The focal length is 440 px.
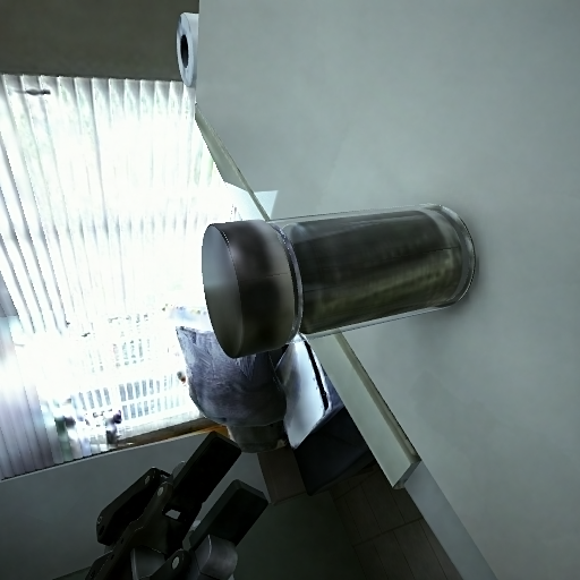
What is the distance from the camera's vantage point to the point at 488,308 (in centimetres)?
16.0

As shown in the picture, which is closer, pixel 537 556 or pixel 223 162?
pixel 537 556

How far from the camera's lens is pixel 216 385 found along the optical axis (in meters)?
1.795

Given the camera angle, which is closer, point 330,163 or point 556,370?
point 556,370

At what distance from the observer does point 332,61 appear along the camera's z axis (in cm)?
22.7

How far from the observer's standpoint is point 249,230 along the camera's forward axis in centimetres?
13.2

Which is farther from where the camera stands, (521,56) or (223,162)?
(223,162)

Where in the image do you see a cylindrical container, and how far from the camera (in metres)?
(373, 258), 0.141 metres

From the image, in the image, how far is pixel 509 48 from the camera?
0.138 meters

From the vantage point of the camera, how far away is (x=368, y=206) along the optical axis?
0.217 m

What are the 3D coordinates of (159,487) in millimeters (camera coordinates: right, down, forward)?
(-75, 113, 252)

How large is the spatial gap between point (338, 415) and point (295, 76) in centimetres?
184.4

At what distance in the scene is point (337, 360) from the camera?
0.881 feet

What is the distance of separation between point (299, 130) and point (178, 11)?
114.7 cm

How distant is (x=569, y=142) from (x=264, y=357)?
174.9 centimetres

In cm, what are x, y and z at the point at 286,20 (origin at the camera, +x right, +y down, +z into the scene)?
(-0.2, -16.2, 26.5)

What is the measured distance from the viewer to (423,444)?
20.6 centimetres

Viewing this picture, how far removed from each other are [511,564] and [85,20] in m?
1.366
